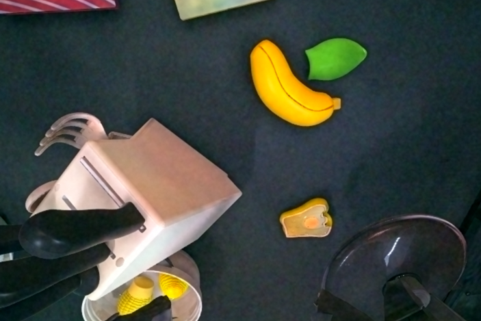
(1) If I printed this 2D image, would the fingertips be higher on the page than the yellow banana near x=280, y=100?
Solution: No.
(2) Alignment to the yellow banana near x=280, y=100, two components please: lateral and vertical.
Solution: Right by 0.021 metres, then up by 0.053 metres.
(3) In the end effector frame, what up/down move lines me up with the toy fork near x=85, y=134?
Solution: Up by 0.038 metres.
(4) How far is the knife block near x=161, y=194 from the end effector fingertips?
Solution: About 0.095 metres.
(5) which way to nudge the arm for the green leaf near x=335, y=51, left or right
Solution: Right.
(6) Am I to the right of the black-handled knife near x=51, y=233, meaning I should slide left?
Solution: Yes.
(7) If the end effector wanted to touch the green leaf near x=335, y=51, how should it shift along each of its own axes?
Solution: Right by 0.070 metres, then up by 0.093 metres, then forward by 0.194 metres.
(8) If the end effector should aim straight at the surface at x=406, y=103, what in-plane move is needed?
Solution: Right by 0.157 metres, then up by 0.047 metres.
